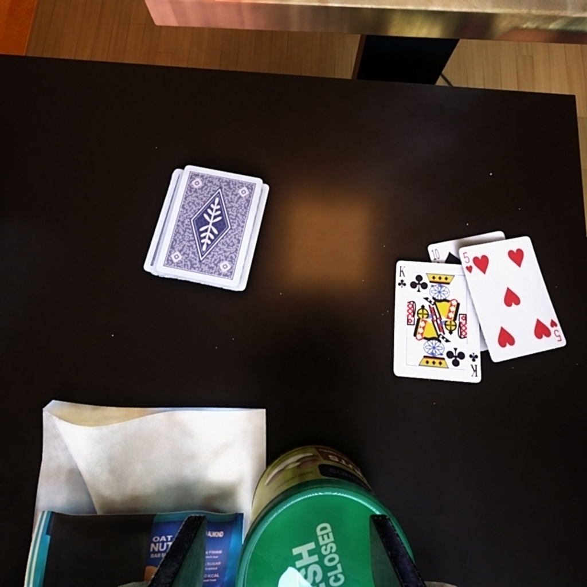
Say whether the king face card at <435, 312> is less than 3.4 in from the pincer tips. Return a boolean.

False

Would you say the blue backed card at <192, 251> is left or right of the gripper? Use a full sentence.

Relative to the gripper, the blue backed card at <192, 251> is on the left.

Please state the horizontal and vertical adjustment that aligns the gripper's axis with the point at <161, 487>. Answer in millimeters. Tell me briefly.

Go 90 mm to the left and 30 mm down.

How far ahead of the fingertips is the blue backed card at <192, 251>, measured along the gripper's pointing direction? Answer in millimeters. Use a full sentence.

Counting only the direction the gripper points, the blue backed card at <192, 251> is ahead of the jaw tips by 88 mm.

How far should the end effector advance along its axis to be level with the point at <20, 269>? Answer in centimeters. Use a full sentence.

The forward offset of the point at <20, 269> from the gripper's fingertips along the gripper's pointing direction is 10.3 cm.

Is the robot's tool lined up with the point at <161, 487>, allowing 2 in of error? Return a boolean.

False

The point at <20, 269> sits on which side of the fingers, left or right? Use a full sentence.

To bring the tool in line with the point at <20, 269>, nudge it left.

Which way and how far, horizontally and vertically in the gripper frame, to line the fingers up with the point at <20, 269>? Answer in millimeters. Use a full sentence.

Move the gripper 217 mm to the left and 126 mm up.

